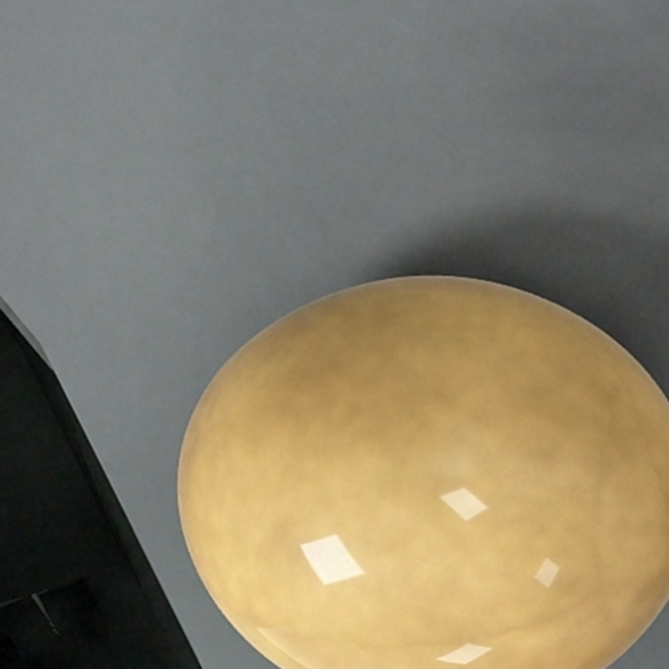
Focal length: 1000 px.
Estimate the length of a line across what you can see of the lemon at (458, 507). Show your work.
Physical size ~ 7.0 cm
Edges: (210, 383), (661, 609)
Size in the image = sqrt((661 - 210)**2 + (609 - 383)**2) = 504 px
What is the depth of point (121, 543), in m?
0.024
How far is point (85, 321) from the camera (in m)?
0.236
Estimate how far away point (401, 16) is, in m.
0.156
